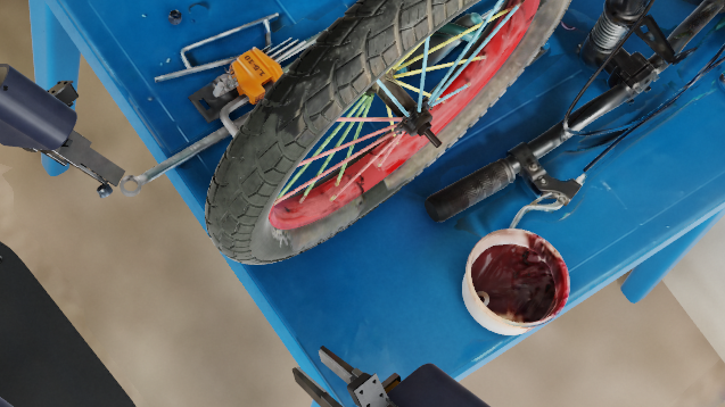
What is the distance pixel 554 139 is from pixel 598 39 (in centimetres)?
12.2

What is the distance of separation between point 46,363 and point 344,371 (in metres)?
0.555

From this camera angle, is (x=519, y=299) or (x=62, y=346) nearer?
(x=519, y=299)

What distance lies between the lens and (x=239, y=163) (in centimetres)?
111.8

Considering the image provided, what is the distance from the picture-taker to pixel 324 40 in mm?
1077

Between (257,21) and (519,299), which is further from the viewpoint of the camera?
(257,21)

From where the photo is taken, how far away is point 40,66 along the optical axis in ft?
6.285

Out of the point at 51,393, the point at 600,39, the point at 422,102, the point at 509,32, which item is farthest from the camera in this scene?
the point at 51,393

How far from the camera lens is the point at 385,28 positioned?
1.067 metres

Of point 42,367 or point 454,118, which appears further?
point 42,367

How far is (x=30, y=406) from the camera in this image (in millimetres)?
1678

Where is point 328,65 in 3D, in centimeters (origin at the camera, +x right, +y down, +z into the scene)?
(-2.7, -10.9, 106.8)

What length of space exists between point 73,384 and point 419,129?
26.49 inches

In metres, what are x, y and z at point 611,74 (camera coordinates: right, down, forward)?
(0.280, -0.145, 1.543)

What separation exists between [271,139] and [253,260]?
20.9 cm

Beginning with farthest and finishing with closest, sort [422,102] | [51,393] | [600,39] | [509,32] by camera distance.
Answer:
[51,393] → [600,39] → [509,32] → [422,102]

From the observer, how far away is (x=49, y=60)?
1866 mm

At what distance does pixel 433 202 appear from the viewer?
1.456m

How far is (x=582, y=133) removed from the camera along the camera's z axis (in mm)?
1498

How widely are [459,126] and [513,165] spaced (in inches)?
3.46

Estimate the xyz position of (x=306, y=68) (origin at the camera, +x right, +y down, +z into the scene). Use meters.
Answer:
(-0.044, -0.107, 1.075)

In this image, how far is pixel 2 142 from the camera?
1362 mm

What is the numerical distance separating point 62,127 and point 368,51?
0.352m
